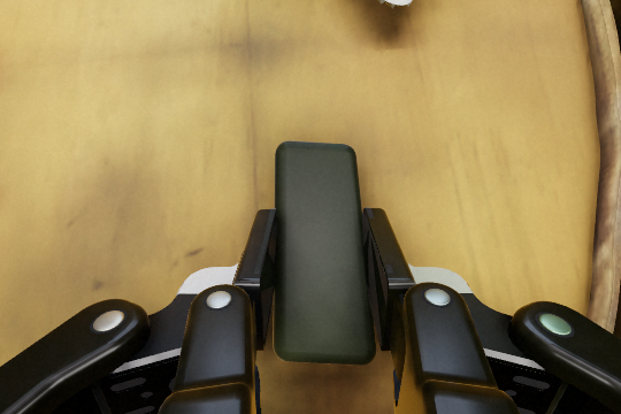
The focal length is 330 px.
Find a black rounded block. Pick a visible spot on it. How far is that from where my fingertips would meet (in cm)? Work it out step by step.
Where the fingertips would meet: pixel (320, 237), depth ~ 11.0 cm
Black rounded block: pixel (328, 186), depth ~ 10.9 cm
Forward = object depth - fingertip depth = 10.9 - 11.0 = -0.1 cm
Right of the fingertips ~ 0.2 cm
Down from the fingertips ~ -1.7 cm
Distance = sqrt(forward**2 + right**2 + down**2) = sqrt((-0.1)**2 + 0.2**2 + (-1.7)**2) = 1.7 cm
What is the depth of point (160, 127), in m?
0.137
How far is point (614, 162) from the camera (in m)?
0.123
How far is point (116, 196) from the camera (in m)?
0.132
